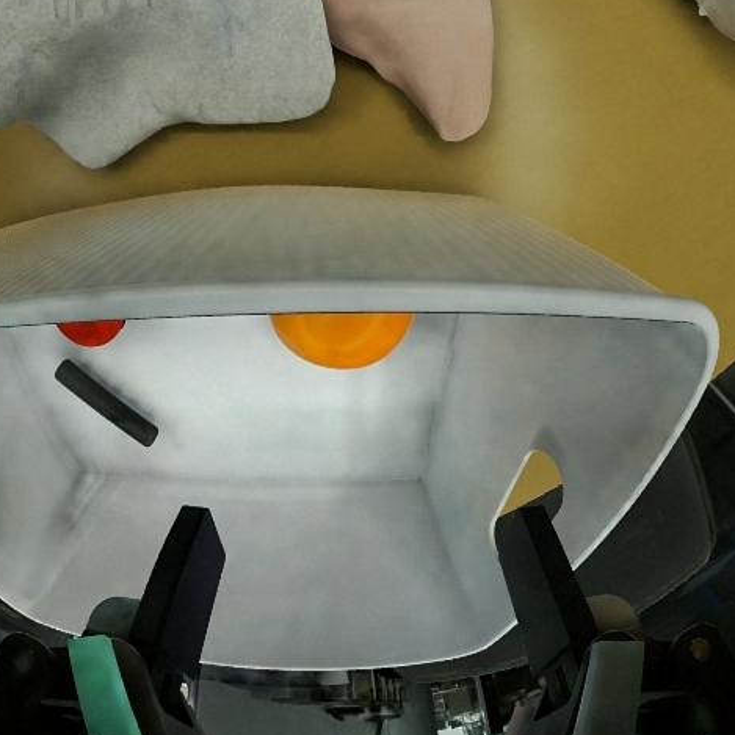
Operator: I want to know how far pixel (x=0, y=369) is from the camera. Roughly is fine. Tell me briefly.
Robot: The range from the camera to pixel (x=0, y=369) is 8in.
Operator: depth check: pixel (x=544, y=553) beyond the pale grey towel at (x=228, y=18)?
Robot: No.
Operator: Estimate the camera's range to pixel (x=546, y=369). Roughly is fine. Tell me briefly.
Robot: The range from the camera to pixel (x=546, y=369) is 6in.
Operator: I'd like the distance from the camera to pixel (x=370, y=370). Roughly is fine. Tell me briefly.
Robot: Pixel (x=370, y=370) has a depth from the camera of 11in.
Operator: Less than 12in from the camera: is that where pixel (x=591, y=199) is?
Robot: Yes.
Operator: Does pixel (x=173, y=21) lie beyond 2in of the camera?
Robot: Yes.
